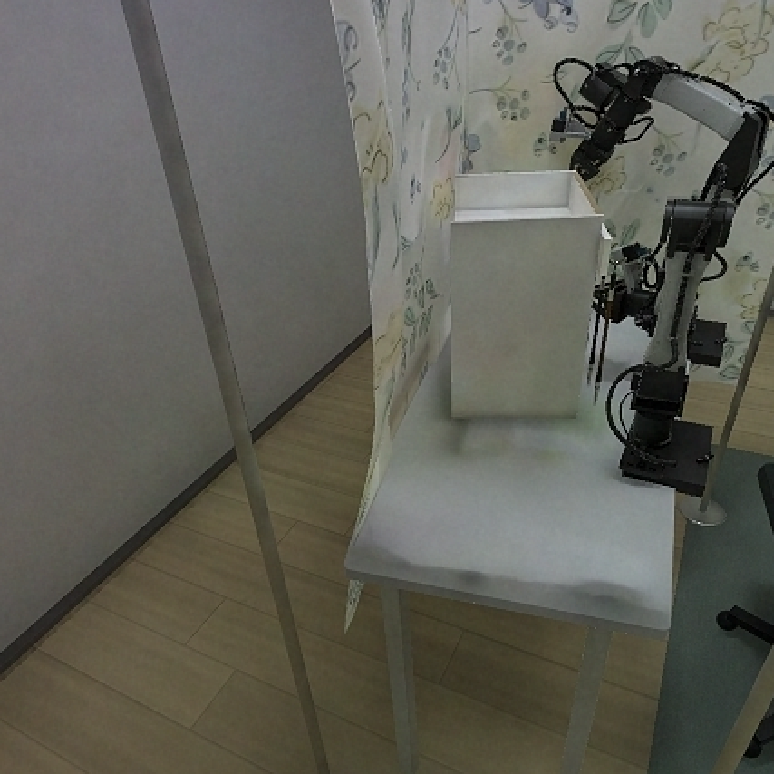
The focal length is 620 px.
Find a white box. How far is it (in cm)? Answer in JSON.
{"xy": [539, 247], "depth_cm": 101.8}
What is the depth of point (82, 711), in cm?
155.1
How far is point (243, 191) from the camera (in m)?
2.11
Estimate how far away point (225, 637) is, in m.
1.71
